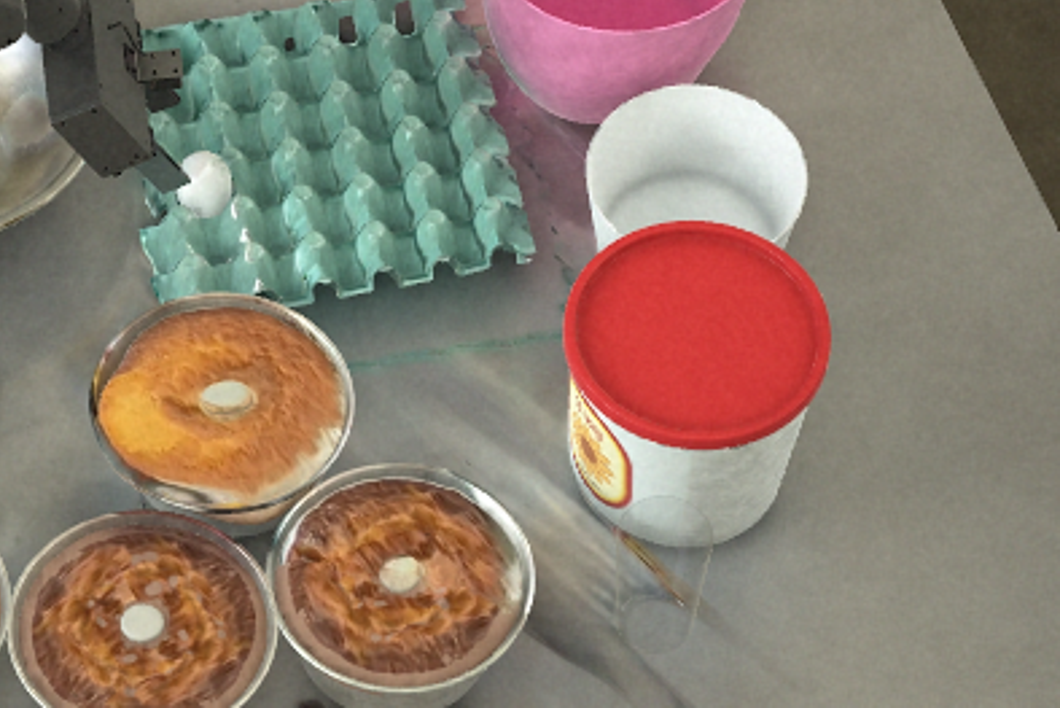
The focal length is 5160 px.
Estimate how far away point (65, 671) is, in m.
3.736
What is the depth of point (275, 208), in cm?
404.1
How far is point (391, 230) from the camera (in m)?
4.065
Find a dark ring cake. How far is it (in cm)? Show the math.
Pixel: (388, 510)
Edges: (274, 581), (521, 581)
Span in pixels = 521 - 274 = 247 px
Actual span ≈ 18.1 cm
Depth = focal length * actual span / span in pixels = 5160 * 18.1 / 247 = 378.1 cm
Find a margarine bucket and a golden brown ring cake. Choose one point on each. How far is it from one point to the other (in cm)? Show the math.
Margarine bucket: at (676, 359), depth ≈ 379.1 cm
Golden brown ring cake: at (235, 464), depth ≈ 384.0 cm
Gap across the image ≈ 33.5 cm
Depth gap = 384.0 - 379.1 = 4.9 cm
Straight-line distance = sqrt(gap across the image^2 + depth gap^2) = sqrt(33.5^2 + 4.9^2) = 33.9 cm
